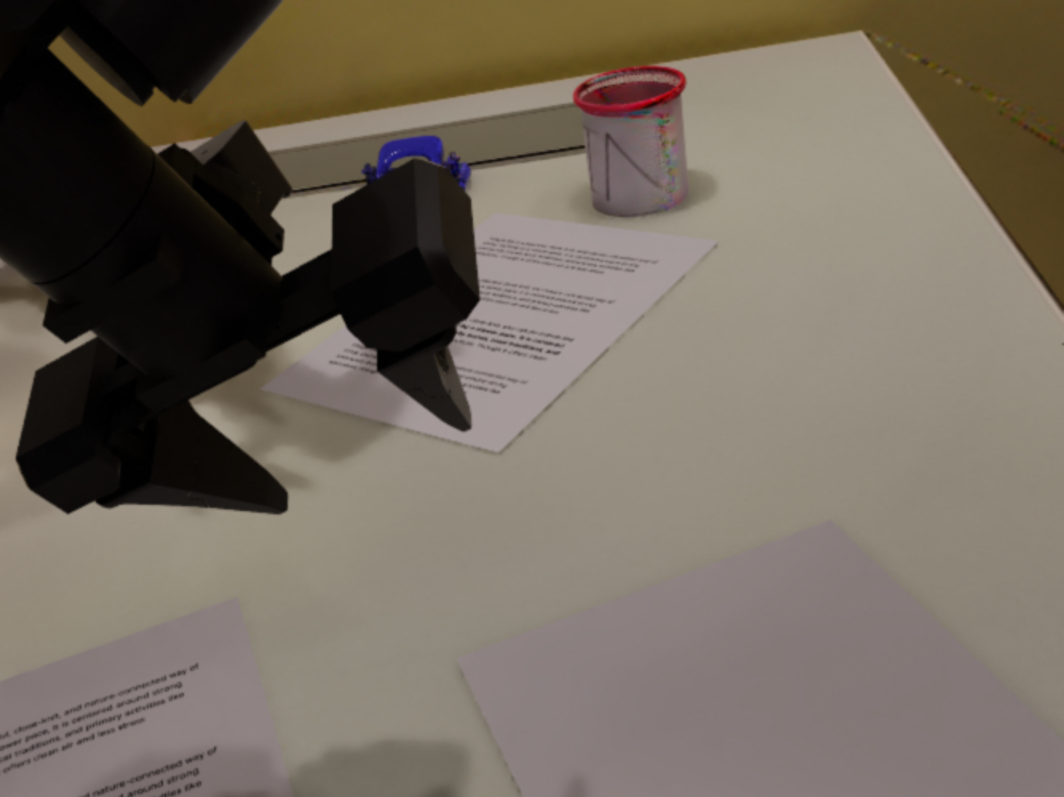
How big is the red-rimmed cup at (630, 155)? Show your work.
Real size ~ 12.6 cm
Opposite edges: (629, 67), (632, 216)
Apparent size = sqrt((632 - 629)**2 + (216 - 67)**2) = 149 px
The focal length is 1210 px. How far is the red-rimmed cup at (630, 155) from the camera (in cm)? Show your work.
Depth = focal length * real size / apparent size = 1210 * 12.6 / 149 = 102.3 cm
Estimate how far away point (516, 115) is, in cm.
122.5
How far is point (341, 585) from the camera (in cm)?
66.5
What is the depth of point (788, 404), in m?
0.726
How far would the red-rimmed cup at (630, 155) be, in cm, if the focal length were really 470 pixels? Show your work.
Depth = focal length * real size / apparent size = 470 * 12.6 / 149 = 39.7 cm
